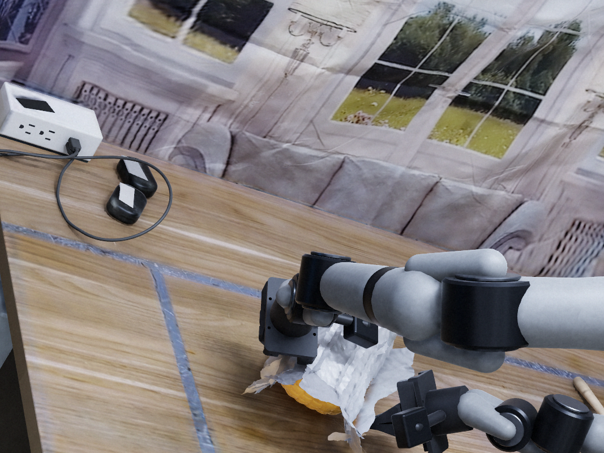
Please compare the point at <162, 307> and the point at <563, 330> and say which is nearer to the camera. the point at <563, 330>
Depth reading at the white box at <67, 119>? 2.06 m
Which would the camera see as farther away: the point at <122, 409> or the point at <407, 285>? the point at <122, 409>
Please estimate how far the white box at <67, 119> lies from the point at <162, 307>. 0.32 m
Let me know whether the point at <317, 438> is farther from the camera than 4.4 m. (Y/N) N
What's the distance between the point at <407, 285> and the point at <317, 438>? 0.48 m
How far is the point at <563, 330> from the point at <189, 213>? 0.86 m
